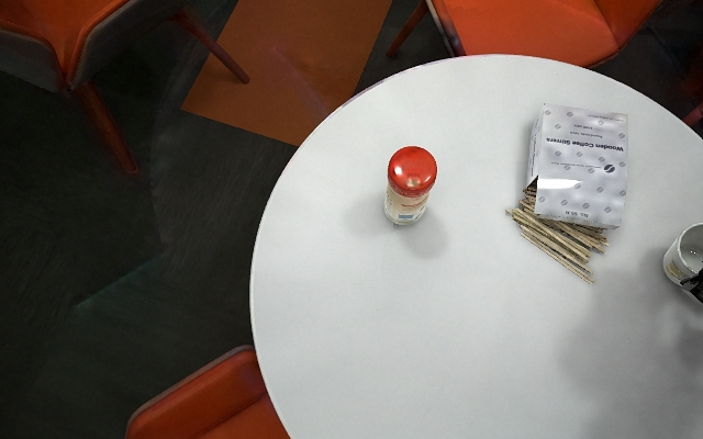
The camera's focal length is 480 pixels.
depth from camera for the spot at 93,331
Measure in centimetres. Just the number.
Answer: 158.4
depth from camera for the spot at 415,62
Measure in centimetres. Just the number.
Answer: 186.3
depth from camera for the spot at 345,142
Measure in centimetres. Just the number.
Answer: 92.8
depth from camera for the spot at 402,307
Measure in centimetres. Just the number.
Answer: 82.2
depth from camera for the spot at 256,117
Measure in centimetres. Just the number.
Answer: 181.6
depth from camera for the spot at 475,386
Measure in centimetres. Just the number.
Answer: 77.7
